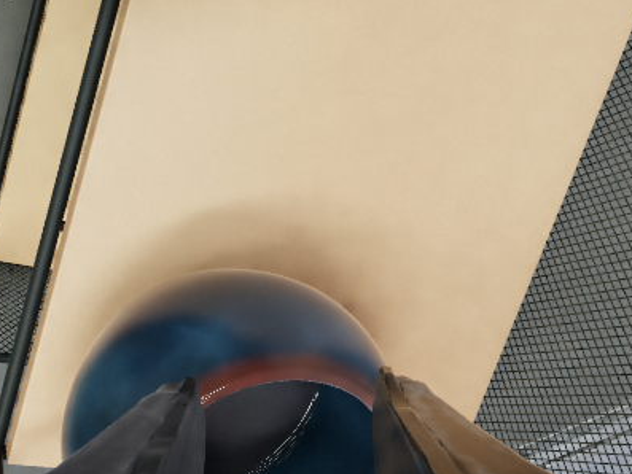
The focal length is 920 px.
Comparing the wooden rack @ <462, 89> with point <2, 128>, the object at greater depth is point <2, 128>.
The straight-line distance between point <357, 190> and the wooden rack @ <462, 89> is 4.3 centimeters.
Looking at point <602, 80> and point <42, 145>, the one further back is point <42, 145>.
